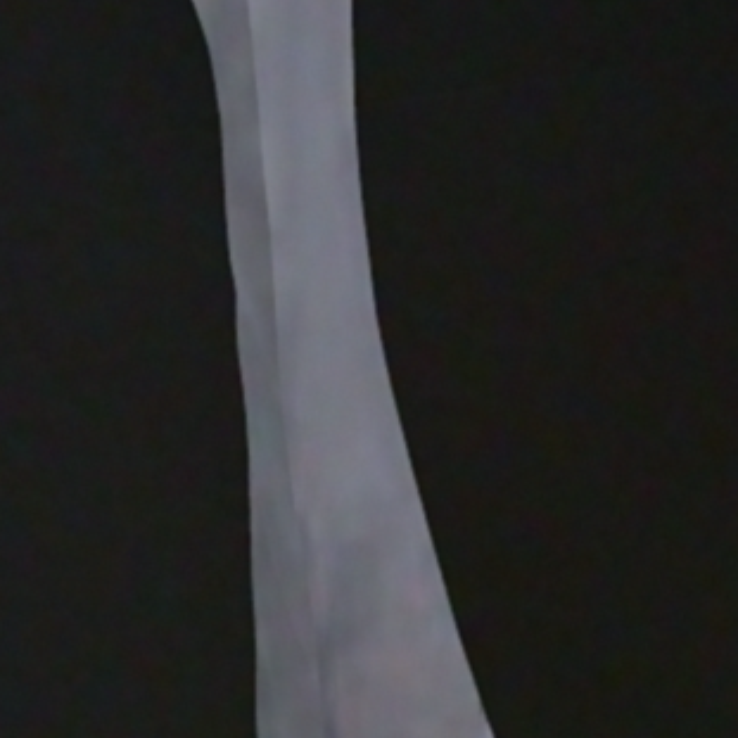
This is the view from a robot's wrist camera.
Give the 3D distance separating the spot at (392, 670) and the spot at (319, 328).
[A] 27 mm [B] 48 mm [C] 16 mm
C
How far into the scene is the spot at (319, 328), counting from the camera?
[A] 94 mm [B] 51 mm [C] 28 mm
A
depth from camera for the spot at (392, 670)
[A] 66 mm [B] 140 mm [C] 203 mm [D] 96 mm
D
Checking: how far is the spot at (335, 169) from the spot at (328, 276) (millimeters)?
7 mm.
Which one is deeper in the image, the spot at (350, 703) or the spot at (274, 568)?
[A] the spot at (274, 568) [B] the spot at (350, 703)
A
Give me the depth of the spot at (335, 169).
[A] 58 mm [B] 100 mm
B
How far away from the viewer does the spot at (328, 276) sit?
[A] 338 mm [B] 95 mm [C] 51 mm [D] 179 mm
B
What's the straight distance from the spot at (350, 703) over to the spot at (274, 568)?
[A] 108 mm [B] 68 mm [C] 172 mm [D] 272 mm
B
